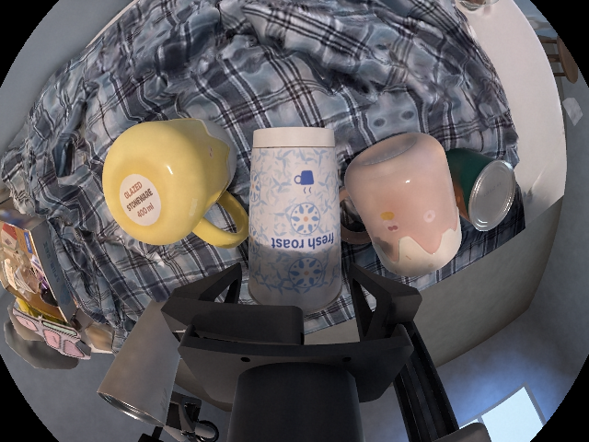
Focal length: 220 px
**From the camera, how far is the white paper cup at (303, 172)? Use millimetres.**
137 mm

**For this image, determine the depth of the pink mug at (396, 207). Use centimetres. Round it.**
13 cm

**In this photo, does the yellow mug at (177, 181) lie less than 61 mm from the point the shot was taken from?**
No

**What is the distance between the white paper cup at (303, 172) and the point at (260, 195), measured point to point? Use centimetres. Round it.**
3 cm

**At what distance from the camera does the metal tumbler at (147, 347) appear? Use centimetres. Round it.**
19 cm

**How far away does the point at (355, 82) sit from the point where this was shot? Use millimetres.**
160 mm

